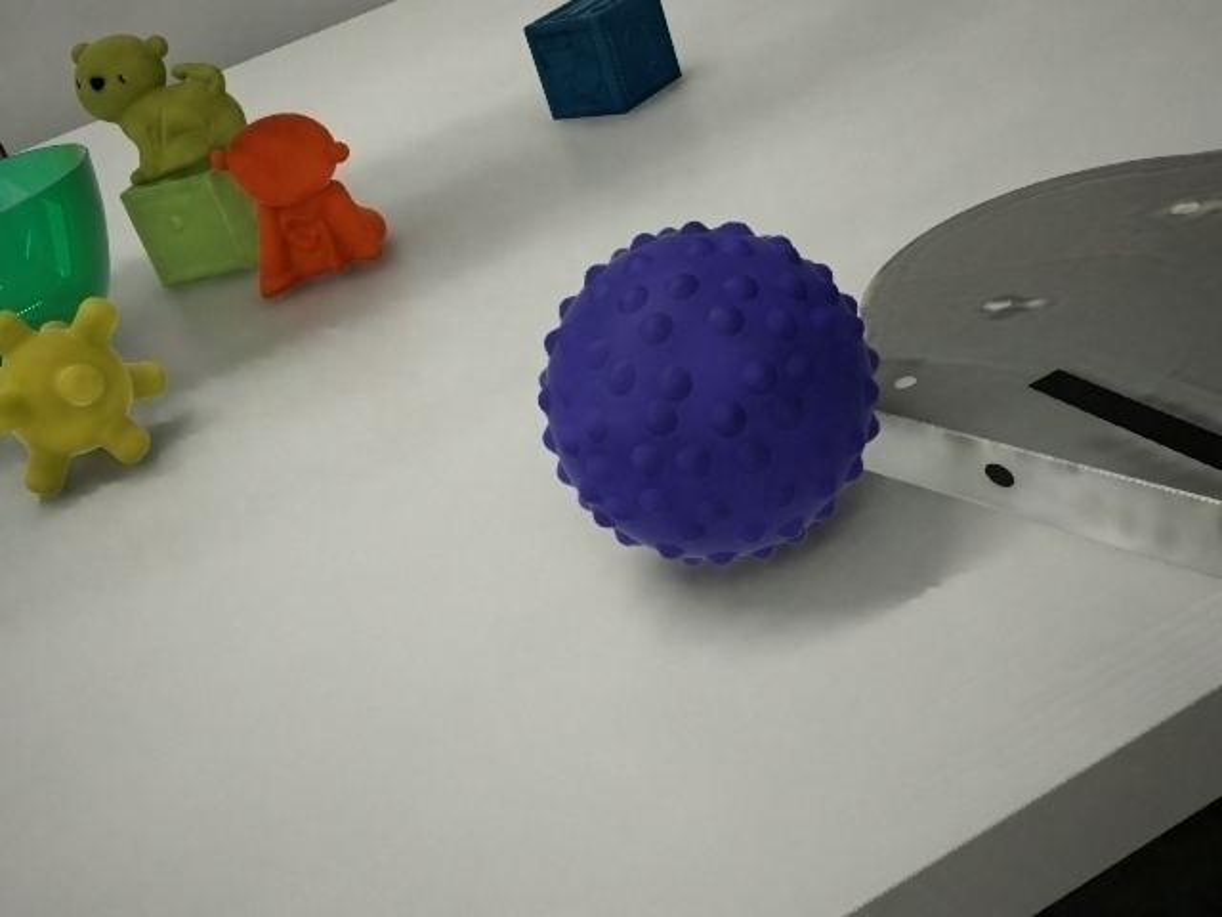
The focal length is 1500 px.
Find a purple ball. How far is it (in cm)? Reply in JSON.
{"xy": [667, 440], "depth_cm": 34.3}
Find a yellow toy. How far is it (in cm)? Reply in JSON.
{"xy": [146, 106], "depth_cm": 74.9}
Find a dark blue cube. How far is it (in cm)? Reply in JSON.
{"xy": [598, 58], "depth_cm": 79.1}
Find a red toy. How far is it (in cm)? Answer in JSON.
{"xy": [277, 178], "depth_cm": 68.1}
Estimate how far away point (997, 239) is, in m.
0.464
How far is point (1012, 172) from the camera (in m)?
0.565
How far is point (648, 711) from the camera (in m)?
0.349
